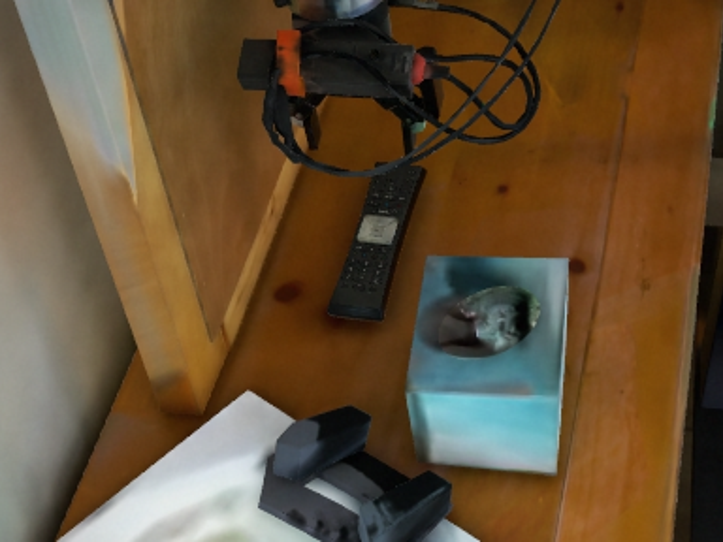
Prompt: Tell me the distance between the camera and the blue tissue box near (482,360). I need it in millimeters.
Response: 1038

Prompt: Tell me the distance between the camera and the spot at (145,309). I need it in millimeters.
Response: 1085

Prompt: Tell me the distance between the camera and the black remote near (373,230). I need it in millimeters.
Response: 1277

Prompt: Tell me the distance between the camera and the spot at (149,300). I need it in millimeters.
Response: 1075

